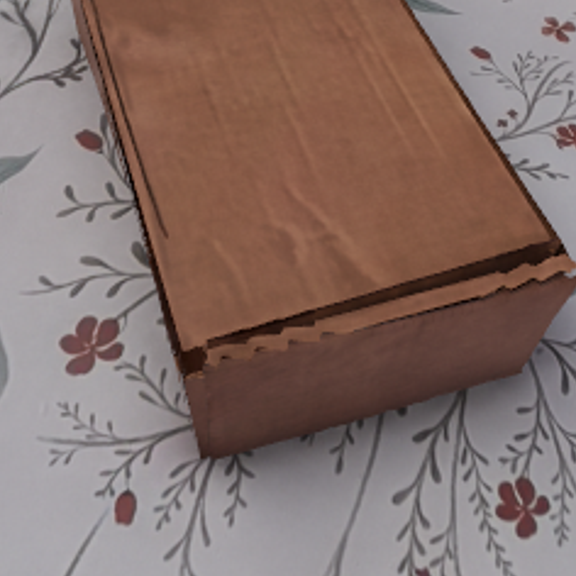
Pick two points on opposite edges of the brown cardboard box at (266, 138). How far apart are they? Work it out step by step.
Physical span ≈ 9.3 cm
Endpoints: (129, 178), (458, 84)
Span in pixels = √((458 − 129)² + (178 − 84)²) = 342 px
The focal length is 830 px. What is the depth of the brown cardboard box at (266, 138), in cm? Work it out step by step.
Depth = focal length × physical span / span in pixels = 830 × 9.3 / 342 = 22.6 cm
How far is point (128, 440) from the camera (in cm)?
21.8
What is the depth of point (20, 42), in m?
0.307
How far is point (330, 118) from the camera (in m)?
0.220
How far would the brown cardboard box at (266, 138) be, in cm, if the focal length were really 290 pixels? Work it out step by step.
Depth = focal length × physical span / span in pixels = 290 × 9.3 / 342 = 7.9 cm
